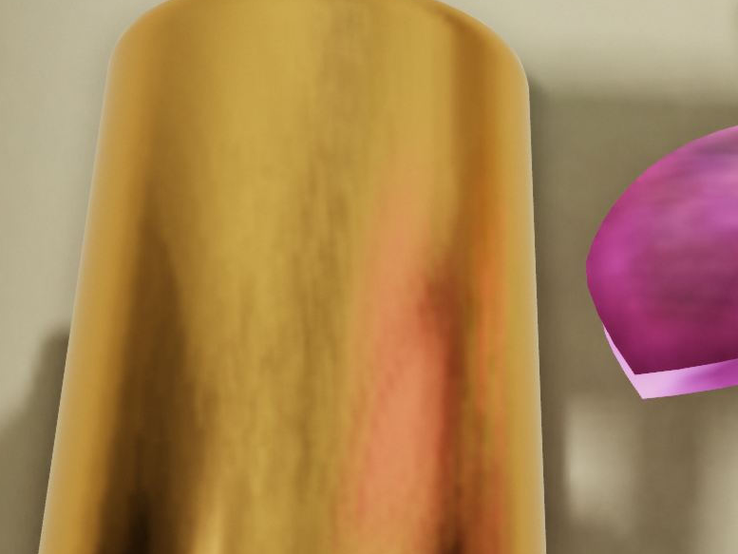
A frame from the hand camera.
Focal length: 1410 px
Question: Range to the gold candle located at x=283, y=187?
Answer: 13.0 cm

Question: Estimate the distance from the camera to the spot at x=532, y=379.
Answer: 14.1 cm

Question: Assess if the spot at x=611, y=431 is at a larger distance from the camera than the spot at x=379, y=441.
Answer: Yep

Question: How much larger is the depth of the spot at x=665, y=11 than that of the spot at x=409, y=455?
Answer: 7.1 cm

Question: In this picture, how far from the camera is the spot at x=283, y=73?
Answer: 13.4 cm

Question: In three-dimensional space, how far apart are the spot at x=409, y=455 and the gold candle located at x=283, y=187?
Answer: 2.7 cm

